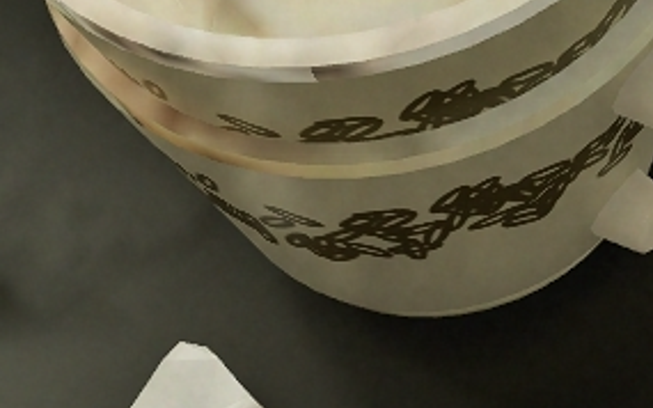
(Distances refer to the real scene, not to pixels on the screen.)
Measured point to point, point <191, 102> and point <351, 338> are 2.2 inches apart.
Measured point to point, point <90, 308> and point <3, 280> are 0.4 inches apart.
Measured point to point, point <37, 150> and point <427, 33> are 3.7 inches apart.
